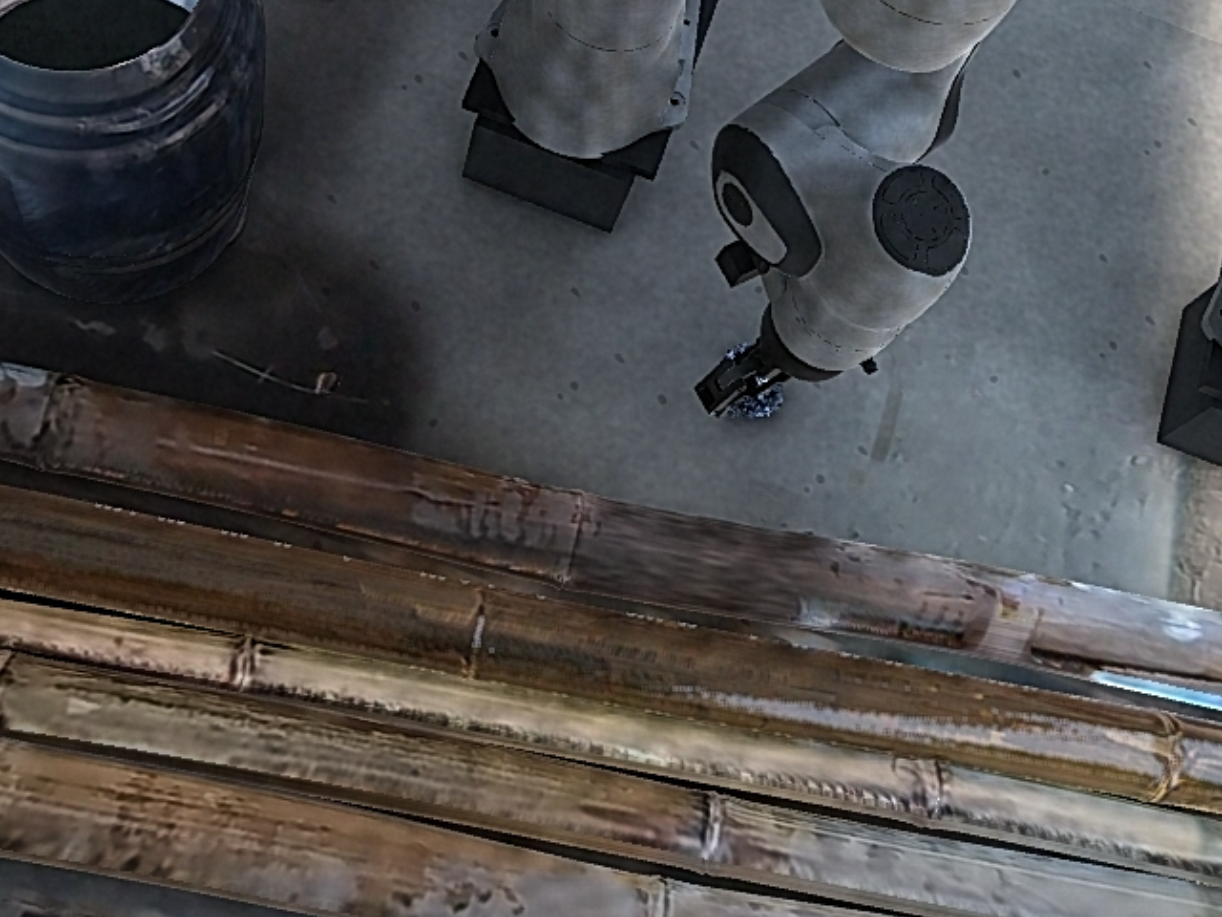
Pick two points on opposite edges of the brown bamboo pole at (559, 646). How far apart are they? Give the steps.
True size ≈ 7.0 cm
Endpoints: (550, 693), (568, 601)
Apparent size = sqrt((568 - 550)^2 + (693 - 601)^2) = 94 px
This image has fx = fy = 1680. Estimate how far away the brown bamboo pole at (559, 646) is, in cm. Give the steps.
Distance from the camera = focal length * true size / apparent size = 1680 * 7.0 / 94 = 125.1 cm
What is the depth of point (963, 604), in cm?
133.1
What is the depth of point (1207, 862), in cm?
131.7
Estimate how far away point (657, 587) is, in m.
1.309
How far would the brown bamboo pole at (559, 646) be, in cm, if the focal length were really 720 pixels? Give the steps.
Distance from the camera = focal length * true size / apparent size = 720 * 7.0 / 94 = 53.6 cm
